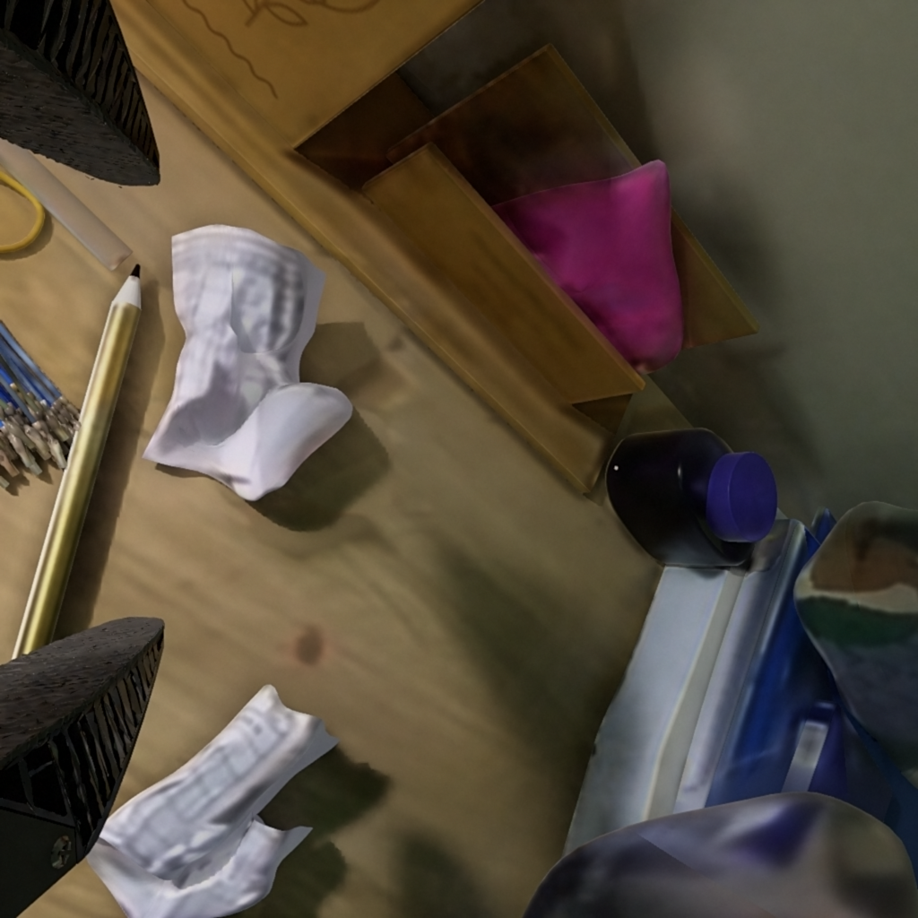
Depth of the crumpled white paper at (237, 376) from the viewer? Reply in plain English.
From the look of it, the crumpled white paper at (237, 376) is 26.0 centimetres from the camera.
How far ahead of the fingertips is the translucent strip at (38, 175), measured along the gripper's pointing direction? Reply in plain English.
In the pointing direction, the distance still to close between the jaws and the translucent strip at (38, 175) is 3.4 centimetres.
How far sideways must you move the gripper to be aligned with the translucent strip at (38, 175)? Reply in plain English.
To line the gripper up with the translucent strip at (38, 175), it needs to move 5.8 centimetres left.
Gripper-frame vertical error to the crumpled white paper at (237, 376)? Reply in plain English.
In the gripper's frame, the crumpled white paper at (237, 376) sits relative to its pointing line, up or down, at 0.9 centimetres up.
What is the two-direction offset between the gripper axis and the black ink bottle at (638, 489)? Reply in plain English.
The horizontal and vertical correction to target the black ink bottle at (638, 489) is 12.4 centimetres right and 3.7 centimetres down.
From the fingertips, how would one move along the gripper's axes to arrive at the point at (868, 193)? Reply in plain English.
Seen from the gripper's frame, the fingertips reach the point at (868, 193) by moving 19.2 centimetres right, 7.2 centimetres up and 11.1 centimetres forward.
